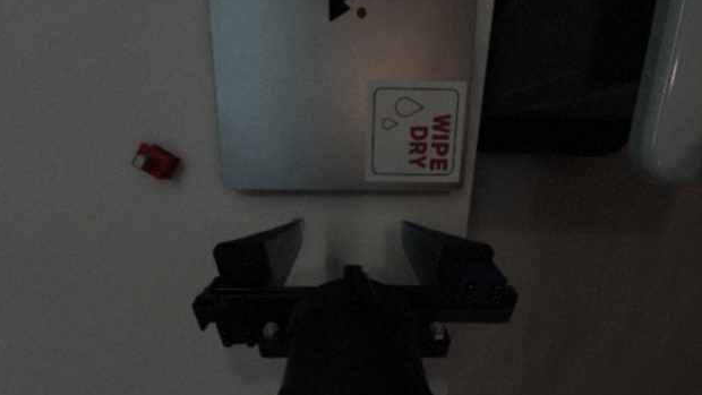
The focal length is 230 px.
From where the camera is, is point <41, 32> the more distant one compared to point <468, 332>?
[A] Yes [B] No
[B]
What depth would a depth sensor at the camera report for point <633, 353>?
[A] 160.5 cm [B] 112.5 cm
[B]
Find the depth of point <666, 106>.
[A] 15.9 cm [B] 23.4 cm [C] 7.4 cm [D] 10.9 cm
[B]
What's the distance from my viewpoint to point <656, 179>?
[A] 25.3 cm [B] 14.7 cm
[A]
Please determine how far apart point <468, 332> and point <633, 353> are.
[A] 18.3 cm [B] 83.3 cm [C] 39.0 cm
[B]
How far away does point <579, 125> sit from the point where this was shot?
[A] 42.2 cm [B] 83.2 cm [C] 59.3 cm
[B]
